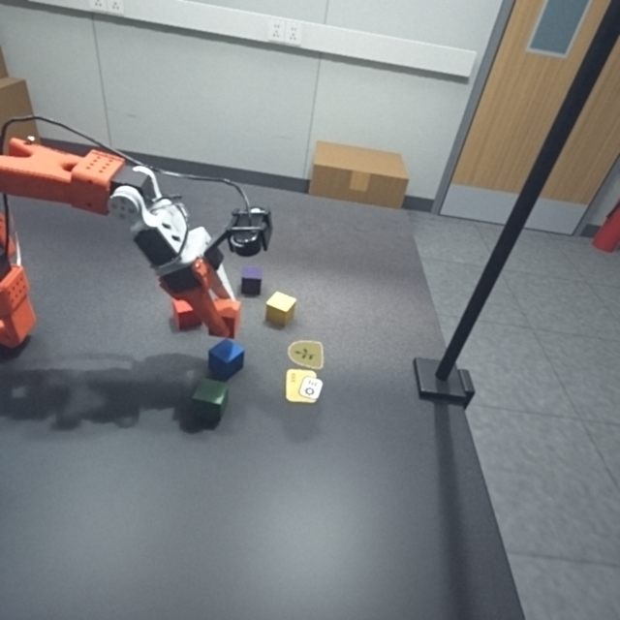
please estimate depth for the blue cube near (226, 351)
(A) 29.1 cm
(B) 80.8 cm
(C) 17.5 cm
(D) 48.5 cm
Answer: D
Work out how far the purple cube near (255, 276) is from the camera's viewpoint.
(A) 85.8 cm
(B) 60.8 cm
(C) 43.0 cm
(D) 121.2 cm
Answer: B
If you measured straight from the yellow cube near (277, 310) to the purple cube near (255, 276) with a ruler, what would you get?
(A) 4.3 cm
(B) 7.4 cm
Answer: B
